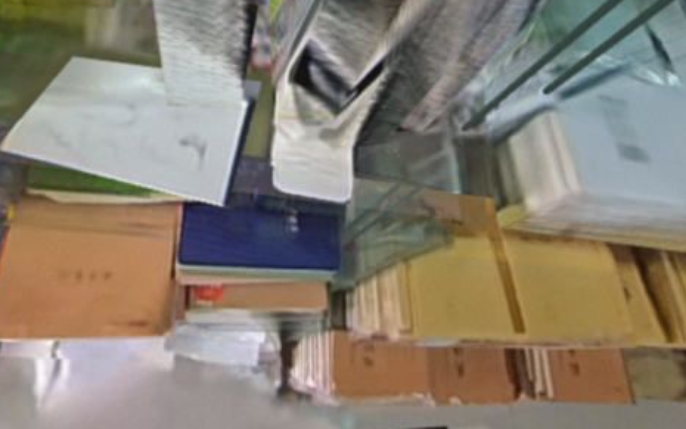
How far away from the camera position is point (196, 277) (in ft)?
1.519

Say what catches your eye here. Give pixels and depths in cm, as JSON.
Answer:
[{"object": "white paper", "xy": [44, 130], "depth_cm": 18.7}]

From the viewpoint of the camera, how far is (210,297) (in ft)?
1.514

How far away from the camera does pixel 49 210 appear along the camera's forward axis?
40.9 centimetres

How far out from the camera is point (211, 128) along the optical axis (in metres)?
0.224

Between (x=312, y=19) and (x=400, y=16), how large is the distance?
0.040m

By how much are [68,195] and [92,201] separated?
2.8cm

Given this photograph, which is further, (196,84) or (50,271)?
(50,271)

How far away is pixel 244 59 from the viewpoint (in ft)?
0.638

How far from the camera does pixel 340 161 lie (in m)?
0.247

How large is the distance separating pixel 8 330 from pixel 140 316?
133 millimetres

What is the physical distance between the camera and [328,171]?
0.241 meters

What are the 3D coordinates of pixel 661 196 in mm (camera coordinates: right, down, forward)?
(196, -11, 272)

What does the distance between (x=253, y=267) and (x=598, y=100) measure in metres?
0.358

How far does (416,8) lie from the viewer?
16.4 cm

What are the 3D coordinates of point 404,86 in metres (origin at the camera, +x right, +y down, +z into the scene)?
(0.029, -0.067, 0.204)

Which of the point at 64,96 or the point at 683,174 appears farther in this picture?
the point at 683,174

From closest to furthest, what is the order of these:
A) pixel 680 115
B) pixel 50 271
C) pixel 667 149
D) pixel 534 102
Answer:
pixel 534 102, pixel 667 149, pixel 680 115, pixel 50 271
